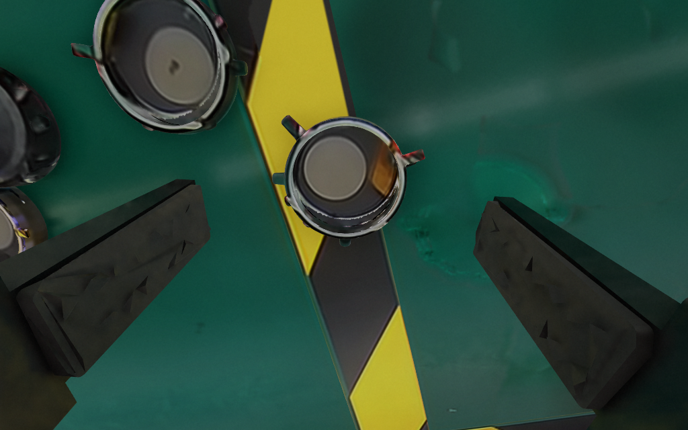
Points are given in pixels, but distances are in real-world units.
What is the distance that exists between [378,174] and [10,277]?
98mm

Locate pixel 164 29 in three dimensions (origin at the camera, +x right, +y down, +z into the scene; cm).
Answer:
(-6.4, -6.6, 9.8)

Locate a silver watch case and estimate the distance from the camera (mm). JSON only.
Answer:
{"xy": [328, 195], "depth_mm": 115}

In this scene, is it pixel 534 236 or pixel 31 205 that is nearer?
pixel 534 236

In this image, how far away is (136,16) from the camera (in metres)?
0.10

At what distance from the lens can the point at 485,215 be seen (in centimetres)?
6.5

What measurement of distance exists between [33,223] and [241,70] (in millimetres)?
118

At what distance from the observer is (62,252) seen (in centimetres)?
3.8

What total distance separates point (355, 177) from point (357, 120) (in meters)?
0.02

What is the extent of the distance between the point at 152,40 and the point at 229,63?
0.03 meters

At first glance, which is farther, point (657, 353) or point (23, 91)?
point (23, 91)

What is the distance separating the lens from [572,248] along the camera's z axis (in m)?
0.04

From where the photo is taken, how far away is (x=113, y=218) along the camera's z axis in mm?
48

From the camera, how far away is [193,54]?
100 mm

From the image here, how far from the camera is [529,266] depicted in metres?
0.05

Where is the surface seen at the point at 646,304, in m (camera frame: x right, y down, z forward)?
(0.037, 0.011, 0.034)

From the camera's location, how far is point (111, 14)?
93 millimetres

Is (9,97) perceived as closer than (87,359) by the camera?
No
